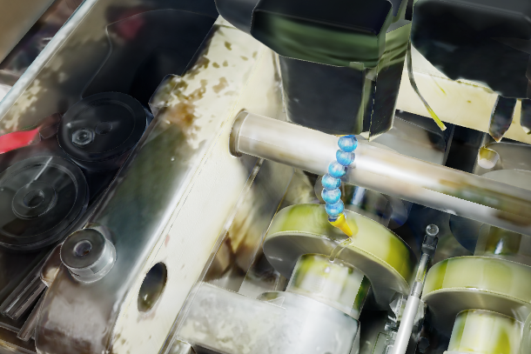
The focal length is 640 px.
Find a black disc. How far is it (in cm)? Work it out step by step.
Position in the image: (89, 125)
Edges: (75, 162), (128, 94)
Size in pixels = √((128 − 75)² + (162 − 94)²) = 86 px
Real size ≈ 8.8 cm
Depth = focal length × real size / size in pixels = 640 × 8.8 / 86 = 65.5 cm
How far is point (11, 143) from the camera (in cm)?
63.6
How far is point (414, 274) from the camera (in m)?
0.65
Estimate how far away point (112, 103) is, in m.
0.65
